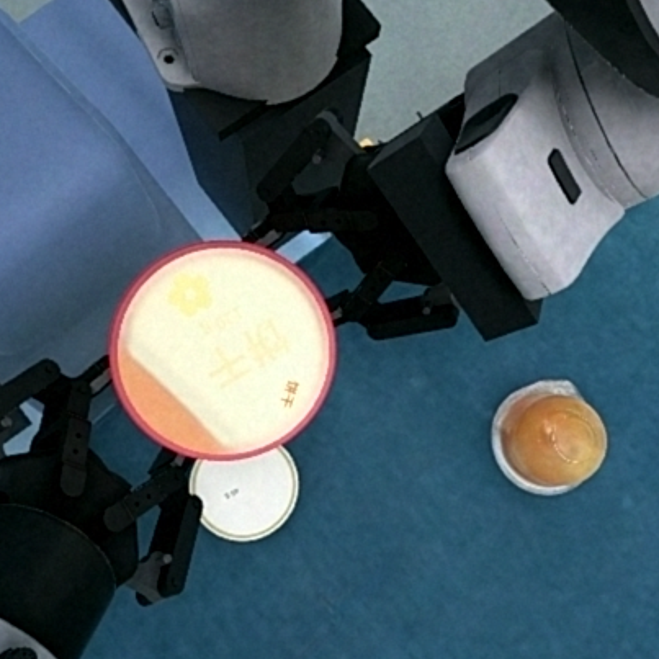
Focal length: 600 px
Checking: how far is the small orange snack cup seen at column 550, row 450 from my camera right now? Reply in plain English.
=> Close to 425 millimeters.
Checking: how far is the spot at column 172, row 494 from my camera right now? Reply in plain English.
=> Close to 336 millimeters.
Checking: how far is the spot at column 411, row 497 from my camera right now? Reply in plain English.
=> Close to 462 millimeters.
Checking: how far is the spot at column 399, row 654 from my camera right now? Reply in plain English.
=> Close to 438 millimeters.
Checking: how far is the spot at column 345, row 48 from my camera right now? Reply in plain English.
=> Close to 518 millimeters.
